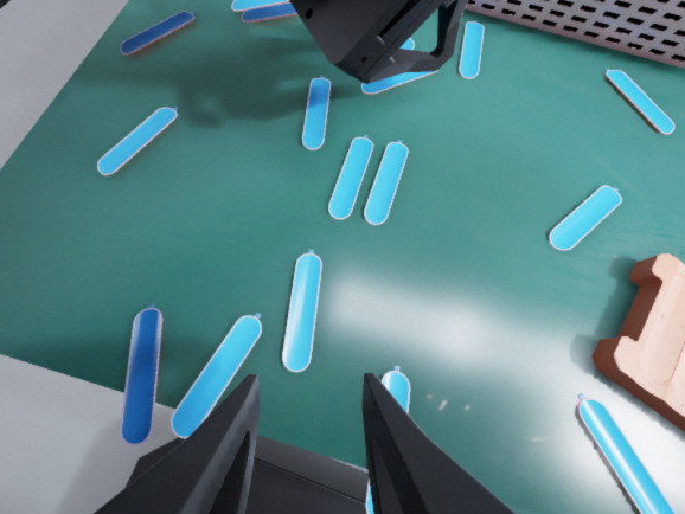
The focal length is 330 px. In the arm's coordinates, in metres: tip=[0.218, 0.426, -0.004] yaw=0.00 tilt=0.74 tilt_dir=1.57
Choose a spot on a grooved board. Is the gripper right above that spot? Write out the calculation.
Grooved board: pixel (657, 357)
Where the gripper would land: (313, 381)
Error right in the image ≈ 0.165 m
Error up in the image ≈ 0.010 m
Image right, in the arm's axes = (cos(yaw), sin(yaw)) = (cos(0.00), sin(0.00)) = (1.000, 0.000)
Image up, in the arm's axes = (-sin(yaw), cos(yaw)) = (0.000, 1.000)
Move = error right × image right + error up × image up = 0.165 × (1.000, 0.000) + 0.010 × (0.000, 1.000) = (0.165, 0.010) m
New position = tip + move = (0.218, 0.426) + (0.165, 0.010) = (0.383, 0.436) m
Distance to move = √(0.165² + 0.010²) = 0.165 m
Lined up (within 0.02 m)? 0.165 ≥ 0.02, so no
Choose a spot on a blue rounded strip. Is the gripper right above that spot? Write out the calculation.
Blue rounded strip: pixel (142, 357)
Where the gripper would land: (313, 381)
Error right in the image ≈ -0.084 m
Error up in the image ≈ 0.012 m
Image right, in the arm's axes = (cos(yaw), sin(yaw)) = (cos(0.00), sin(0.00)) = (1.000, 0.000)
Image up, in the arm's axes = (-sin(yaw), cos(yaw)) = (0.000, 1.000)
Move = error right × image right + error up × image up = -0.084 × (1.000, 0.000) + 0.012 × (0.000, 1.000) = (-0.084, 0.012) m
New position = tip + move = (0.218, 0.426) + (-0.084, 0.012) = (0.134, 0.438) m
Distance to move = √((-0.084)² + 0.012²) = 0.085 m
Lined up (within 0.02 m)? 0.085 ≥ 0.02, so no
